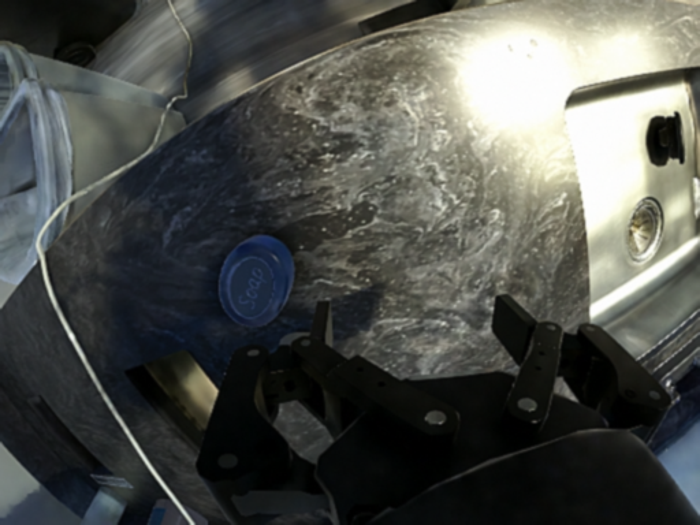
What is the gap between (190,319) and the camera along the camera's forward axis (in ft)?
0.90

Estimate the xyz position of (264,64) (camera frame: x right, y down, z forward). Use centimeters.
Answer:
(-29.8, -68.8, 91.5)

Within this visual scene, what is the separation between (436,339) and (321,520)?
1.415 feet

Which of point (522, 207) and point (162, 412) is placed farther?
point (162, 412)

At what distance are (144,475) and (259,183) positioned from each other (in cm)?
59.4

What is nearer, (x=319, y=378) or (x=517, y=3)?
(x=319, y=378)

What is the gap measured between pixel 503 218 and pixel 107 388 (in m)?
0.52

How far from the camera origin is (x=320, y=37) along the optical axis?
0.88 m

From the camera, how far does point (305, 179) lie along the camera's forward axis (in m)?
0.23

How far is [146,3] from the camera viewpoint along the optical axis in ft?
2.56

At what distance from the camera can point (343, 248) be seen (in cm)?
24.7

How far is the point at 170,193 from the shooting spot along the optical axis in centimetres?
23.2

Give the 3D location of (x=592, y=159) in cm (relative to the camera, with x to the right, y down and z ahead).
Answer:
(35.3, -15.0, 34.3)

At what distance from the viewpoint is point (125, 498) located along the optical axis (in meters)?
0.48

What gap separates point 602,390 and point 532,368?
1.54 inches

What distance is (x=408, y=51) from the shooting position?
19.3 cm

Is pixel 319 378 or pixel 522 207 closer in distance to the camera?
pixel 319 378
